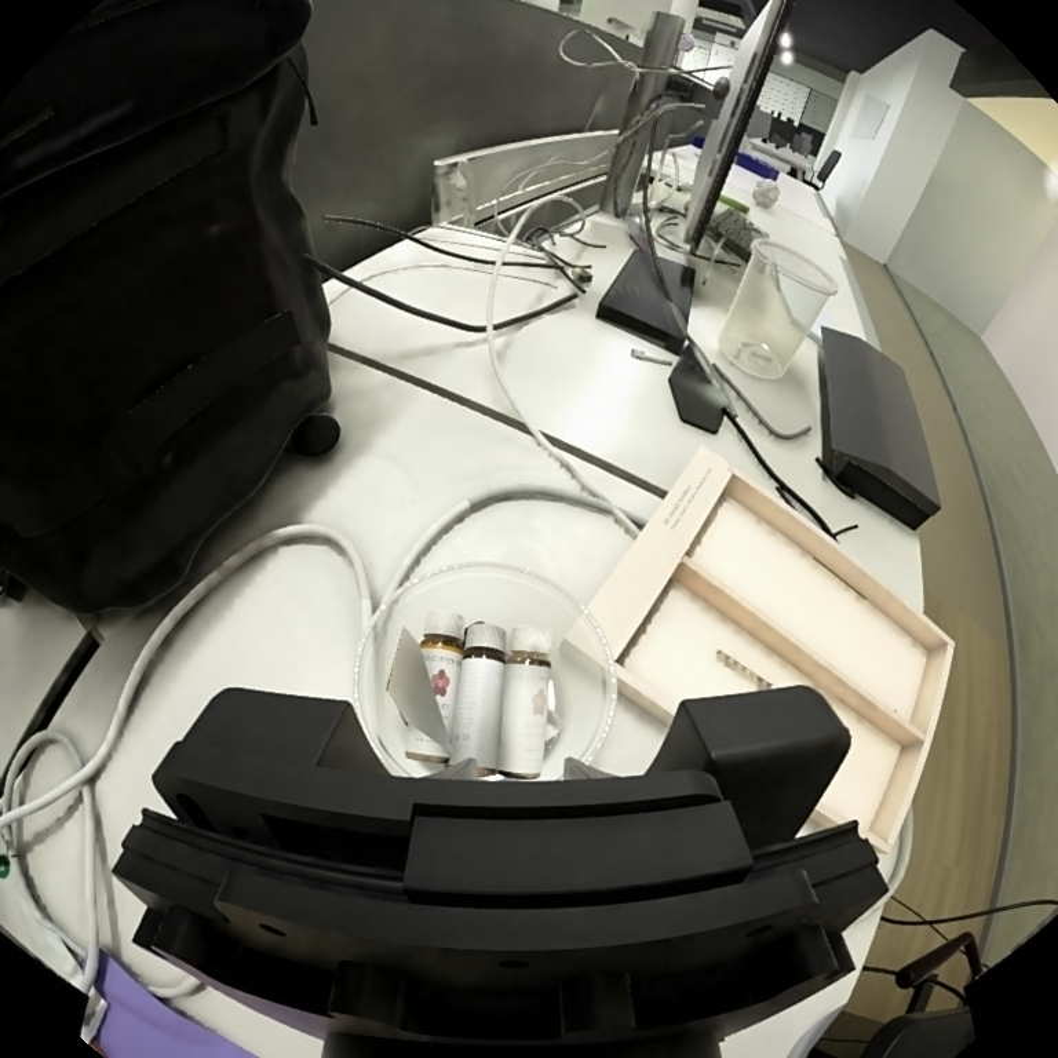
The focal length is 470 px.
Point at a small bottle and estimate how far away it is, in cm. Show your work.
Position in the image: (526, 700)
Edges: (502, 701), (547, 704)
Apparent size = sqrt((547 - 502)^2 + (704 - 701)^2) = 45 px
Real size: about 2.2 cm
Distance from the camera = focal length * real size / apparent size = 470 * 2.2 / 45 = 23.0 cm
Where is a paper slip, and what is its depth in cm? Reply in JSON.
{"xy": [412, 697], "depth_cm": 20.7}
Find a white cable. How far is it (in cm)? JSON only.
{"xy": [278, 536], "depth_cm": 28.9}
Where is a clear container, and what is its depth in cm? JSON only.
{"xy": [766, 346], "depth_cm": 44.7}
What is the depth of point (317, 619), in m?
0.27
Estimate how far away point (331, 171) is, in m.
0.40
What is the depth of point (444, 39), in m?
0.37
